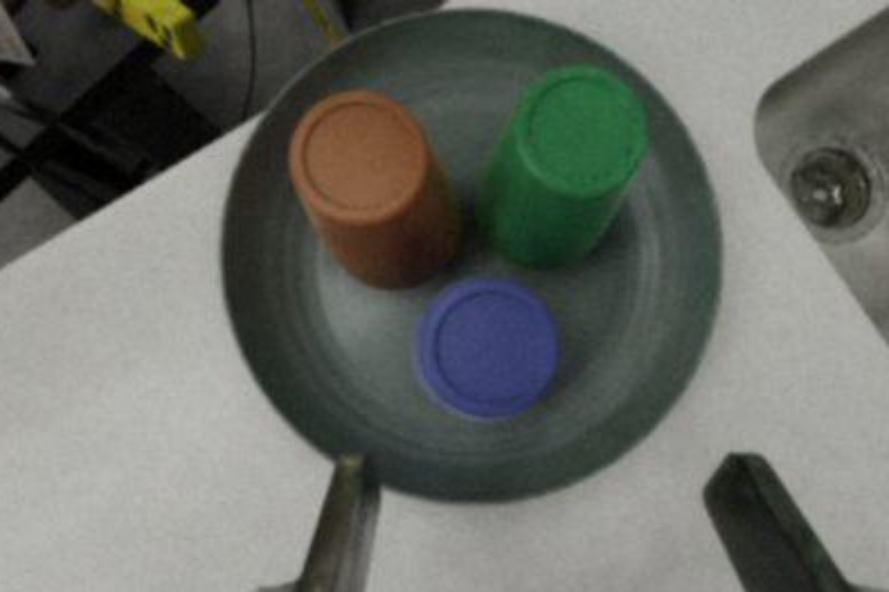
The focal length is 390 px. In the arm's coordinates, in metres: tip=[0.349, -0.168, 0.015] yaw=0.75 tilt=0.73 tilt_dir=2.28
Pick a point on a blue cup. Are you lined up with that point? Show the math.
Blue cup: at (509, 347)
Where the gripper would land if lowered straight down: (520, 409)
Error right in the image ≈ -0.004 m
Error up in the image ≈ 0.023 m
Image right, in the arm's axes = (cos(yaw), sin(yaw)) = (cos(0.75), sin(0.75)) = (0.732, 0.682)
Image up, in the arm's axes = (-sin(yaw), cos(yaw)) = (-0.682, 0.732)
Move = error right × image right + error up × image up = -0.004 × (0.732, 0.682) + 0.023 × (-0.682, 0.732) = (-0.019, 0.014) m
New position = tip + move = (0.349, -0.168) + (-0.019, 0.014) = (0.330, -0.154) m
Distance to move = √((-0.019)² + 0.014²) = 0.024 m
Lined up (within 0.02 m)? 0.024 ≥ 0.02, so no
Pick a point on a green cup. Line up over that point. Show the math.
Green cup: at (584, 169)
Where the gripper would land if lowered straight down: (520, 409)
Error right in the image ≈ 0.025 m
Error up in the image ≈ 0.089 m
Image right, in the arm's axes = (cos(yaw), sin(yaw)) = (cos(0.75), sin(0.75)) = (0.732, 0.682)
Image up, in the arm's axes = (-sin(yaw), cos(yaw)) = (-0.682, 0.732)
Move = error right × image right + error up × image up = 0.025 × (0.732, 0.682) + 0.089 × (-0.682, 0.732) = (-0.042, 0.082) m
New position = tip + move = (0.349, -0.168) + (-0.042, 0.082) = (0.307, -0.086) m
Distance to move = √((-0.042)² + 0.082²) = 0.092 m
Lined up before moving (within 0.02 m)? 0.092 ≥ 0.02, so no
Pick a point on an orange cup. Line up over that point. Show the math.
Orange cup: at (381, 158)
Where the gripper would land if lowered straight down: (520, 409)
Error right in the image ≈ -0.051 m
Error up in the image ≈ 0.092 m
Image right, in the arm's axes = (cos(yaw), sin(yaw)) = (cos(0.75), sin(0.75)) = (0.732, 0.682)
Image up, in the arm's axes = (-sin(yaw), cos(yaw)) = (-0.682, 0.732)
Move = error right × image right + error up × image up = -0.051 × (0.732, 0.682) + 0.092 × (-0.682, 0.732) = (-0.100, 0.033) m
New position = tip + move = (0.349, -0.168) + (-0.100, 0.033) = (0.249, -0.135) m
Distance to move = √((-0.100)² + 0.033²) = 0.105 m
Lined up before moving (within 0.02 m)? 0.105 ≥ 0.02, so no
